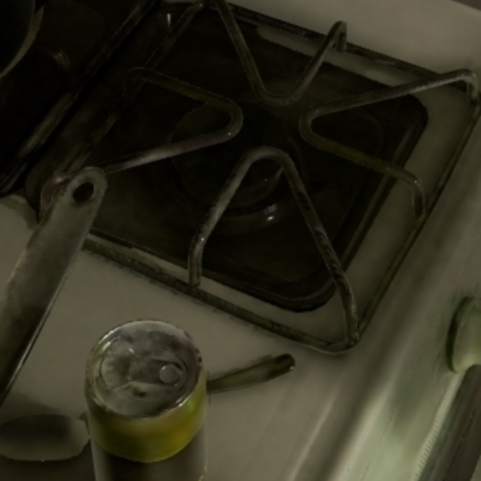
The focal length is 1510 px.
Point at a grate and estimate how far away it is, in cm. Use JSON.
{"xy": [352, 331], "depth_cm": 87.6}
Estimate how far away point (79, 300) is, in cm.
89.3
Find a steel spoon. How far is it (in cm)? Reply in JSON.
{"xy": [55, 446], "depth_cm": 82.6}
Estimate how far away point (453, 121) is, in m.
1.02
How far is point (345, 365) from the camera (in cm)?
88.2
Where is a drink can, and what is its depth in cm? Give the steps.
Location: (164, 463)
Opposite edges: (87, 414), (205, 411)
Size in pixels = sqrt((205 - 87)^2 + (414 - 411)^2) = 118 px
True size: about 5.5 cm
Distance from the camera = focal length * true size / size in pixels = 1510 * 5.5 / 118 = 70.4 cm
